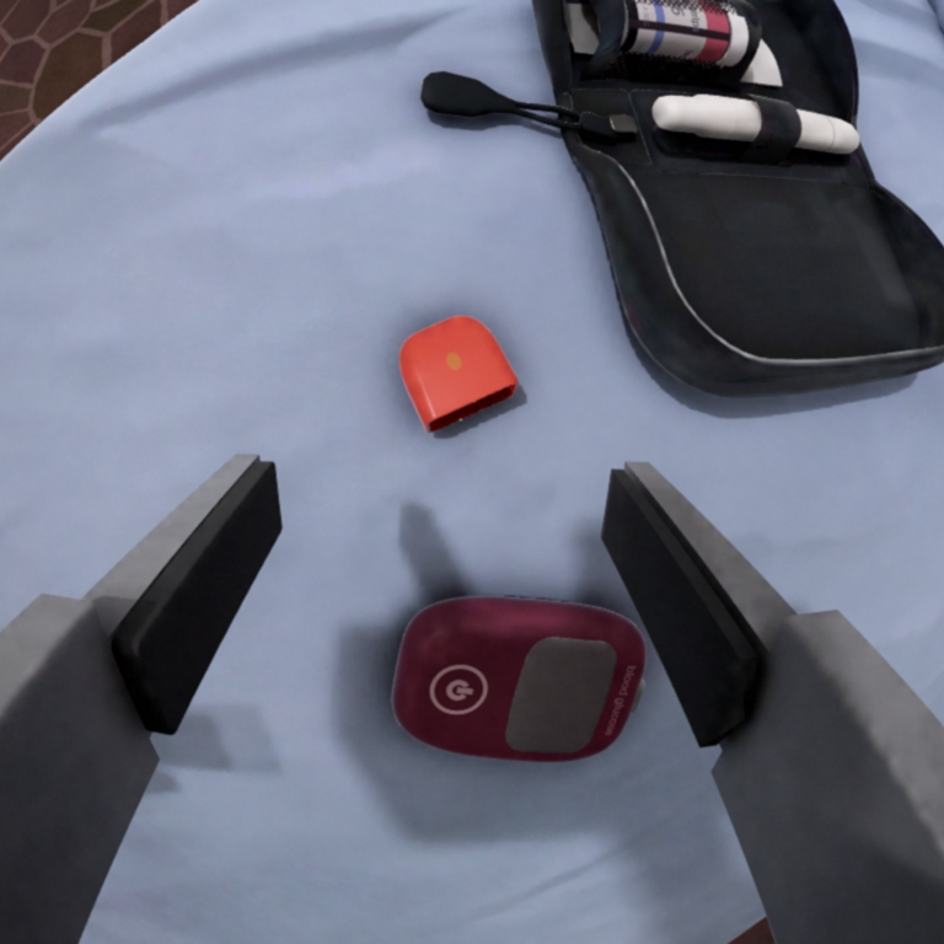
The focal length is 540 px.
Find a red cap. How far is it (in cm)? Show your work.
Location: (471, 373)
Opposite edges: (407, 390), (500, 347)
Span in the image = √((500 − 407)² + (390 − 347)²) = 102 px
True span ≈ 2.8 cm
Distance from the camera = focal length × true span ÷ span in the image = 540 × 2.8 ÷ 102 = 14.8 cm
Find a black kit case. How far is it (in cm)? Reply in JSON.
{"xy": [703, 224], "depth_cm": 14.8}
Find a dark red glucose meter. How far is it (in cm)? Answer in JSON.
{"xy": [569, 679], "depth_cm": 14.9}
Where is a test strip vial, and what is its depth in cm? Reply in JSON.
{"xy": [700, 43], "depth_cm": 12.5}
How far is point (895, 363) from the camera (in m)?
0.12
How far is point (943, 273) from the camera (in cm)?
13.2
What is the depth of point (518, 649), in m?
0.15
